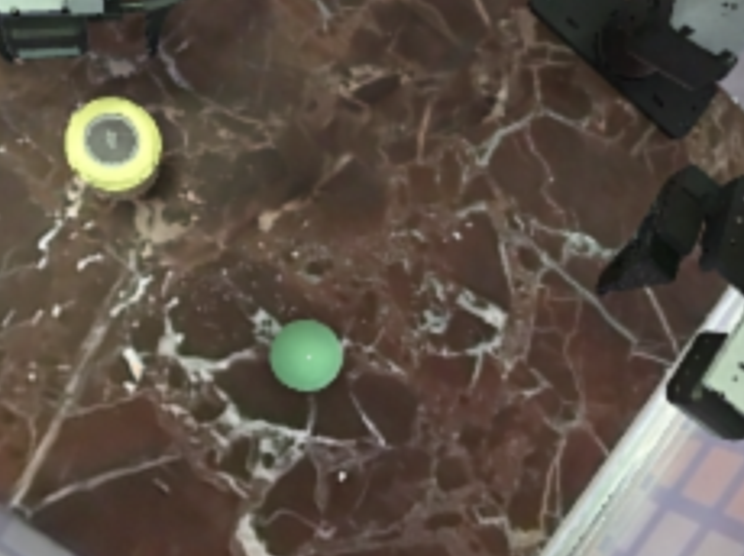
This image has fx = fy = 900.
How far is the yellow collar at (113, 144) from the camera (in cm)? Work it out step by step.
Physical span ~ 6.2 cm
Edges: (79, 110), (146, 177)
Apparent span = sqrt((146 - 79)**2 + (177 - 110)**2) = 95 px
Depth = focal length * physical span / apparent span = 900 * 6.2 / 95 = 58.7 cm
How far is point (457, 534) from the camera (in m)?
0.815
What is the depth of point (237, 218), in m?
0.764
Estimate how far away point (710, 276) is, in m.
0.879
